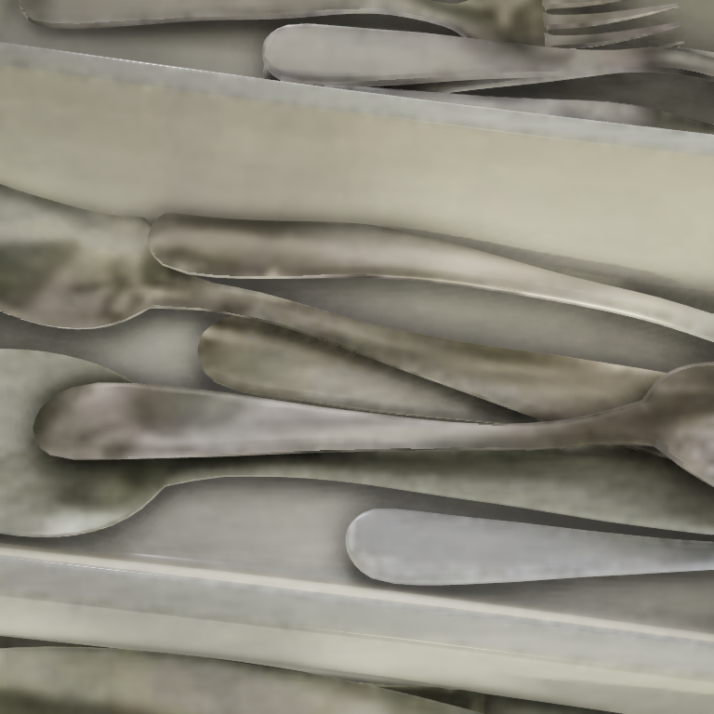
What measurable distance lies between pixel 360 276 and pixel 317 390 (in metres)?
0.03

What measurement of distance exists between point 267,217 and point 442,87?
57mm

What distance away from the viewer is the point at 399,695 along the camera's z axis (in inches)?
5.71

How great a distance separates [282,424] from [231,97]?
0.204ft

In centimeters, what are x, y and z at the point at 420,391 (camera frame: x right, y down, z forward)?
(1.3, 0.7, 17.2)

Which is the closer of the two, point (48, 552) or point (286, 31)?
point (48, 552)

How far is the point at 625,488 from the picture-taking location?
160mm

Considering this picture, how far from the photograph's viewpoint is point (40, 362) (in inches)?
6.57

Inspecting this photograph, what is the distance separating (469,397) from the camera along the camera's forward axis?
6.79 inches

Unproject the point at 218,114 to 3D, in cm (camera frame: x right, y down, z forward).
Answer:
(-2.6, -4.6, 15.5)

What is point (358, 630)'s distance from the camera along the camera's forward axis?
0.12 m

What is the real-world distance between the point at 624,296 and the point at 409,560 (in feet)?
0.23

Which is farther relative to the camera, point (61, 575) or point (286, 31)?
point (286, 31)

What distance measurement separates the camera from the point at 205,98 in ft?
0.50

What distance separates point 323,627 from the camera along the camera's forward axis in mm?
119

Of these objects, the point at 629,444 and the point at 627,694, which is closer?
the point at 627,694

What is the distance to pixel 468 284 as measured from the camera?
0.17m
